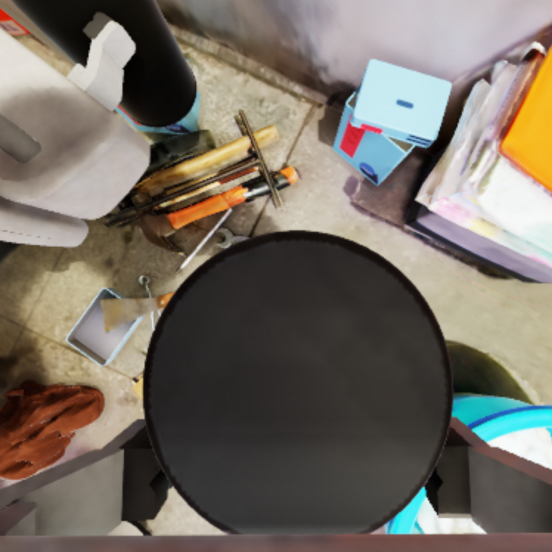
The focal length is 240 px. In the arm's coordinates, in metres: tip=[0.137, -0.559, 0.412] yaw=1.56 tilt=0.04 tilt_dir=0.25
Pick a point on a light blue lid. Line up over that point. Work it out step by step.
Light blue lid: pixel (408, 109)
Where the gripper would land: (296, 303)
Offset right in the picture ~ 0.149 m
Offset up in the picture ~ 0.269 m
Picture right, in the arm's axes = (cos(yaw), sin(yaw)) = (cos(1.56), sin(1.56)) = (0.011, 1.000)
Picture up, in the arm's axes = (-sin(yaw), cos(yaw)) = (-1.000, 0.011)
Move = offset right * picture right + offset up * picture up = 0.149 * (0.011, 1.000) + 0.269 * (-1.000, 0.011) = (-0.267, 0.152) m
Target = tip + move = (0.137, -0.559) + (-0.267, 0.152) = (-0.130, -0.407) m
Length of the move = sqrt((-0.267)**2 + 0.152**2) = 0.307 m
Lined up before moving (within 0.02 m)? 0.307 >= 0.02, so no
